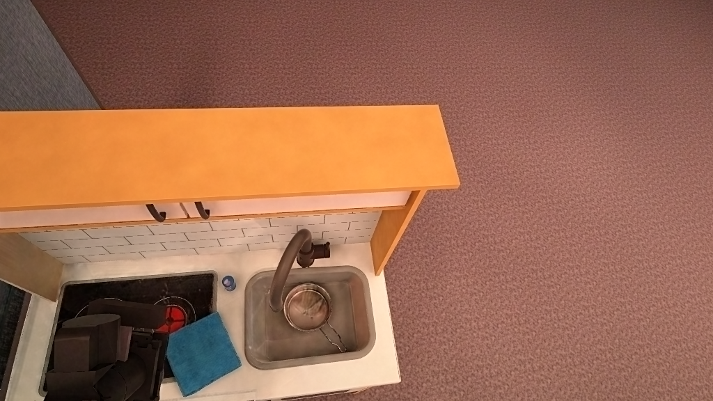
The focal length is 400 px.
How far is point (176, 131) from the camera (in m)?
0.429
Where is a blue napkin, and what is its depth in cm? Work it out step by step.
Pixel: (190, 351)
Edges: (187, 325), (213, 382)
Apparent size = sqrt((213 - 187)^2 + (382 - 325)^2) = 63 px
True size ≈ 11.1 cm
Depth = focal length * true size / apparent size = 400 * 11.1 / 63 = 70.5 cm
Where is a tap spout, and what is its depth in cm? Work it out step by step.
Pixel: (276, 285)
Edges: (270, 307), (307, 229)
Apparent size = sqrt((307 - 270)^2 + (307 - 229)^2) = 86 px
True size ≈ 14.4 cm
Depth = focal length * true size / apparent size = 400 * 14.4 / 86 = 67.0 cm
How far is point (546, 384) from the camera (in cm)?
139.1
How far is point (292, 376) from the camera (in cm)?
72.5
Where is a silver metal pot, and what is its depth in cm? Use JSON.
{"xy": [311, 297], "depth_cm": 85.8}
